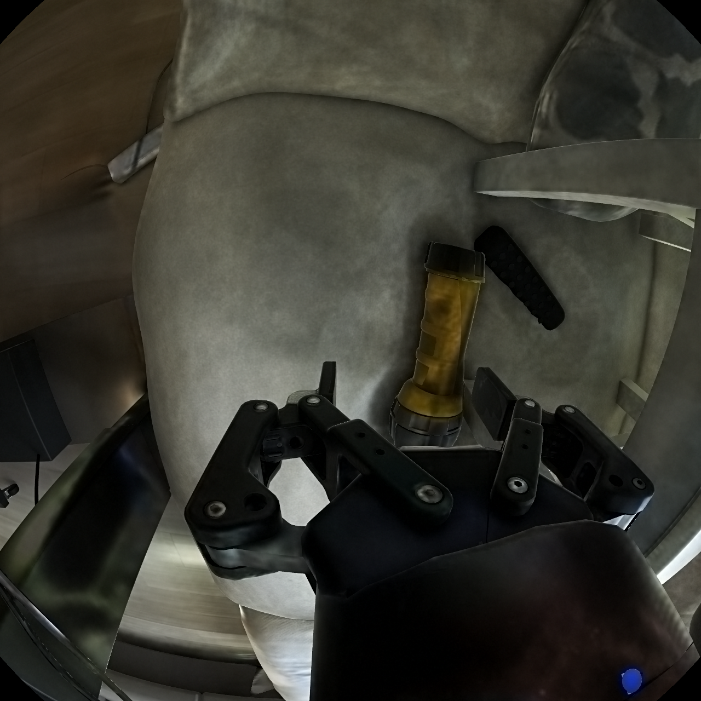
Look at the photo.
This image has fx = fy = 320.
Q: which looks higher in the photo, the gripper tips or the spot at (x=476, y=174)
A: the spot at (x=476, y=174)
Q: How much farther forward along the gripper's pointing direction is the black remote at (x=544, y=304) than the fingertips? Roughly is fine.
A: 15 centimeters
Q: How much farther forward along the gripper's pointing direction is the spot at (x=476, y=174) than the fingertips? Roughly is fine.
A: 14 centimeters
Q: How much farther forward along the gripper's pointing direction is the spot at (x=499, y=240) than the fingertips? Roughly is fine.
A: 14 centimeters
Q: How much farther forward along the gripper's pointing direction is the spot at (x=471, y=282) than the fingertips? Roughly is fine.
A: 11 centimeters
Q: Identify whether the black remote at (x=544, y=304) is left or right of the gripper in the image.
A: right
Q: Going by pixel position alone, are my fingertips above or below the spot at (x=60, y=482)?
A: above
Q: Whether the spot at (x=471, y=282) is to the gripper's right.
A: yes
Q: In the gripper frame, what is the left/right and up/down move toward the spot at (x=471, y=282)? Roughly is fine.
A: right by 7 centimeters, then up by 3 centimeters
